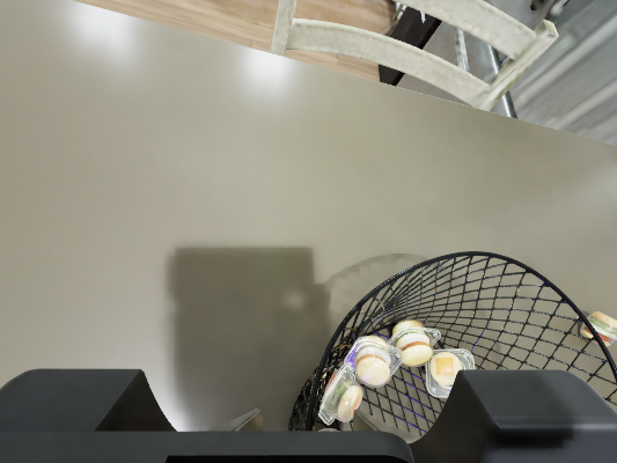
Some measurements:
**Work out how far the black mesh basket at (328, 354) is from the camera's viewpoint.
[A] 0.14 meters
[B] 0.07 meters
[C] 0.04 meters**
A

**Depth check: is the wooden chair at (524, 39) in front of the surface at (100, 228) from the camera's point of view?
[A] Yes
[B] No**
B

**Need to know how much deeper the surface at (418, 103) is than the wrapped snack at (372, 353).
[A] 0.29 meters
[B] 0.16 meters
[C] 0.52 meters
[D] 0.09 meters**
B

